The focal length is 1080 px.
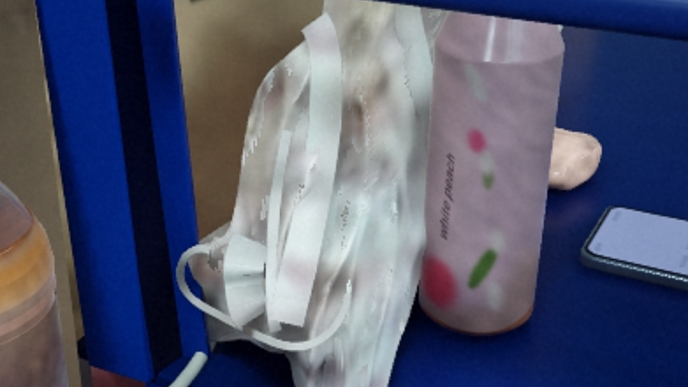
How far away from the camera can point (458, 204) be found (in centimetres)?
52.5

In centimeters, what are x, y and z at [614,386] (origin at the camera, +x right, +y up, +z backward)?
(13.0, -9.3, -52.5)

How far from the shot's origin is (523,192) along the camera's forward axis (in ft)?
1.709

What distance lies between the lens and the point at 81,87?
0.420 m

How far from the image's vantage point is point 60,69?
0.419 meters

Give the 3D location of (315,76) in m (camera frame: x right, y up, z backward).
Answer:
(-0.013, 0.054, -0.500)

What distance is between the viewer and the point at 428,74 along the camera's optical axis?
535mm

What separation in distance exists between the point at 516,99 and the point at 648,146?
12.62 inches

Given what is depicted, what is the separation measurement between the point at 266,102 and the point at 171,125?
7.8 cm

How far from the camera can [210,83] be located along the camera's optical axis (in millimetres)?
609

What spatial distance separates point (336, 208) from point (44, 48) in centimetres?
15.0

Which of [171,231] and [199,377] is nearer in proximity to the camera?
[171,231]

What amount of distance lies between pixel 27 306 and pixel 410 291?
0.277m

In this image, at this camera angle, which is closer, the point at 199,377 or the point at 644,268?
the point at 199,377

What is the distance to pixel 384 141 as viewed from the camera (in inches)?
20.09

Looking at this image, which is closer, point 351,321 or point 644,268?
point 351,321

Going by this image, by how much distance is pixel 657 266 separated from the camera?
0.612 meters
